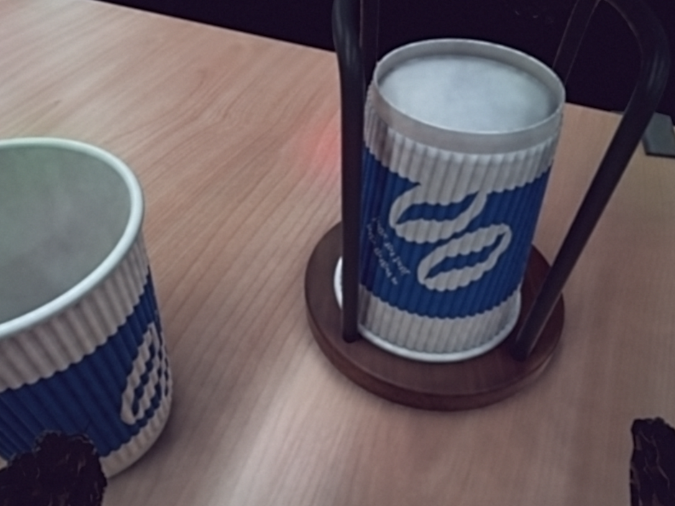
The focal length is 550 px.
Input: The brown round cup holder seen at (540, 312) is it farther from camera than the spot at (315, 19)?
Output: No
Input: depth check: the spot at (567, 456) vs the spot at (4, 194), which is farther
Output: The spot at (567, 456).
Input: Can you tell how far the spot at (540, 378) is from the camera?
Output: The depth is 0.216 meters.
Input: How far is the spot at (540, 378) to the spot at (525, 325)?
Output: Just about 0.035 meters.
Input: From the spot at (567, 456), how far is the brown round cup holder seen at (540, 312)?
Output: Approximately 0.053 meters.
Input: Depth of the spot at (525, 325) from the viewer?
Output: The depth is 0.194 meters.
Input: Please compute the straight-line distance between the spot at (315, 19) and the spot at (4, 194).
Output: 1.236 meters
